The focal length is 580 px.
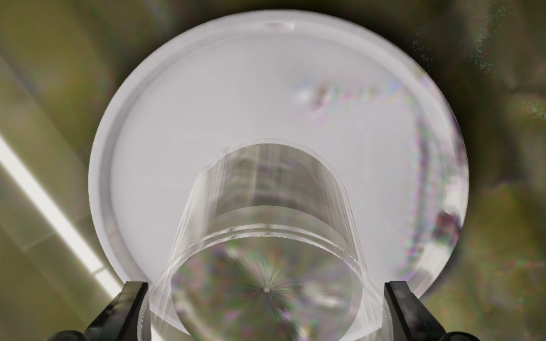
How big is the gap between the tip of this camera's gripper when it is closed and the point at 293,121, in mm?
73

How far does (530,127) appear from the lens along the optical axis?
0.242 metres

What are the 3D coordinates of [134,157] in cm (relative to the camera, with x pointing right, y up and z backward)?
(-5.6, 0.5, -23.5)

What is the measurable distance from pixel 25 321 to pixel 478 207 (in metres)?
0.218

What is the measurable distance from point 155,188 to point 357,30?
10.2 cm

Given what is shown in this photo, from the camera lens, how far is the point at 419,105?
0.741 feet

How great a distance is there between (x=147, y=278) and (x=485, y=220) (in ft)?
0.498

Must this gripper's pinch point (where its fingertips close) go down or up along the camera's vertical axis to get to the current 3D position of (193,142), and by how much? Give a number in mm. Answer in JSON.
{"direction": "up", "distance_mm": 51}

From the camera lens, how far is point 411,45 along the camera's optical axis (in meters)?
0.229

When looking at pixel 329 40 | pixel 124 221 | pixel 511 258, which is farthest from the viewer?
pixel 511 258

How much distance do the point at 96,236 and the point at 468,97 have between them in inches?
6.77

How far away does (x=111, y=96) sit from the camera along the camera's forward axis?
0.779 feet

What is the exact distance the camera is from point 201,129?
230 mm

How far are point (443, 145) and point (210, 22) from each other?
0.335 ft

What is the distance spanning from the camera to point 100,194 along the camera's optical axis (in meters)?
0.236

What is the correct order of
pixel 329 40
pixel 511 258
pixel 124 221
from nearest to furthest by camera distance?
pixel 329 40 < pixel 124 221 < pixel 511 258

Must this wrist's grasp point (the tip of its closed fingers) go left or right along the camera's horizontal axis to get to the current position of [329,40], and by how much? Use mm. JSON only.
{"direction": "right", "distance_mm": 23}

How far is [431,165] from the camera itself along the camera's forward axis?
23.6 cm

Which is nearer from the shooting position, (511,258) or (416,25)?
(416,25)

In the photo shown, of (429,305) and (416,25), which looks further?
(429,305)

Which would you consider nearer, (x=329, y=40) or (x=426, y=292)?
(x=329, y=40)

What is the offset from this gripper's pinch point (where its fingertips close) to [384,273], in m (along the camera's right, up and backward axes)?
(0.051, -0.006, -0.069)

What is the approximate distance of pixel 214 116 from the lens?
0.748 ft

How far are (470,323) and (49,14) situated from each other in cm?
23.2

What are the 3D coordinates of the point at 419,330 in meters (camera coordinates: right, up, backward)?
(0.037, -0.040, -0.147)

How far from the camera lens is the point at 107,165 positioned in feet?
0.768

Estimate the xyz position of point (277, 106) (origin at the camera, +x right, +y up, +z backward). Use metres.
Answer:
(0.002, 0.025, -0.227)
